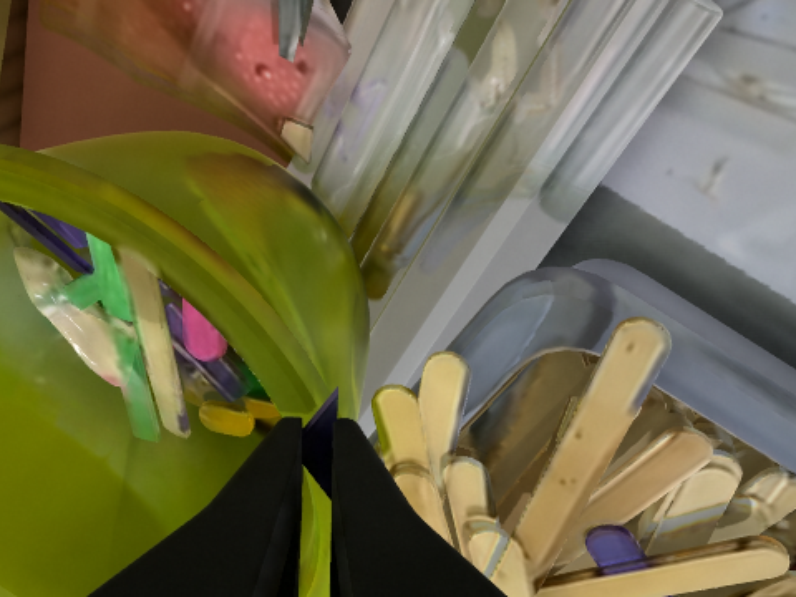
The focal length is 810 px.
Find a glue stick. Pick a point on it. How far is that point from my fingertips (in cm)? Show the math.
Where the fingertips would meet: pixel (317, 452), depth ≈ 11.8 cm
Glue stick: pixel (498, 168), depth ≈ 17.9 cm
Ahead = object depth − fingertip depth = 17.9 − 11.8 = 6.1 cm
Right of the fingertips ≈ 3.9 cm
Down from the fingertips ≈ -5.1 cm
Straight-line distance = √(ahead² + right² + down²) = √(6.1² + 3.9² + (-5.1)²) = 8.9 cm
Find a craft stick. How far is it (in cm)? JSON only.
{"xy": [483, 513], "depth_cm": 16.7}
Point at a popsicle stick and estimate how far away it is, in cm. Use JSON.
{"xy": [519, 569], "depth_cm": 16.4}
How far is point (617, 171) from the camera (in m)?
0.192
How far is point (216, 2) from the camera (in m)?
0.185
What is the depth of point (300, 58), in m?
0.185
